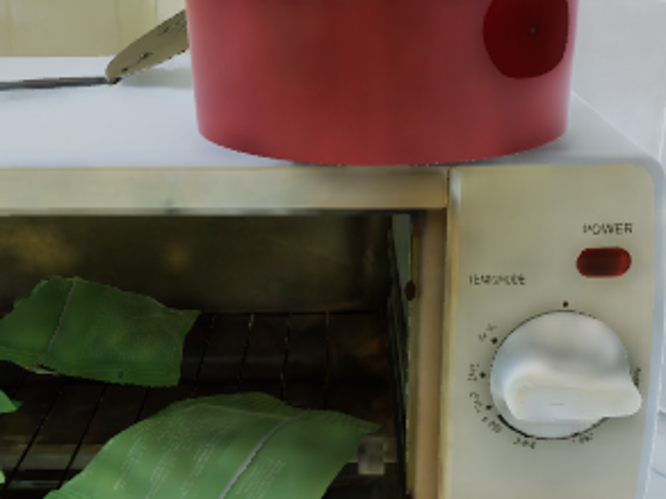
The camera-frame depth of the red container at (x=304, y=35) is 24.1 cm.
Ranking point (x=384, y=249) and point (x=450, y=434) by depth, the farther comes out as point (x=384, y=249).
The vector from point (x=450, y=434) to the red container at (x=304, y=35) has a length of 12.3 cm.
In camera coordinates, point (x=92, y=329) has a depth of 39.3 cm.
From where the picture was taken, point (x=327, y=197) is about 25.7 cm away.
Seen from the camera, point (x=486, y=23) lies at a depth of 24.1 cm.
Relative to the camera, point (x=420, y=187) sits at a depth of 25.6 cm.
